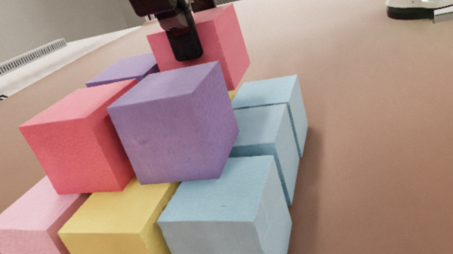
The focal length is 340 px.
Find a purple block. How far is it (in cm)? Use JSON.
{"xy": [164, 113], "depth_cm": 20.5}
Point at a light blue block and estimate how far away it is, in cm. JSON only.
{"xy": [267, 89], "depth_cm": 33.2}
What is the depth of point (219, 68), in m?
0.246
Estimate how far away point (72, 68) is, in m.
1.026
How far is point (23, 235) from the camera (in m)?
0.228
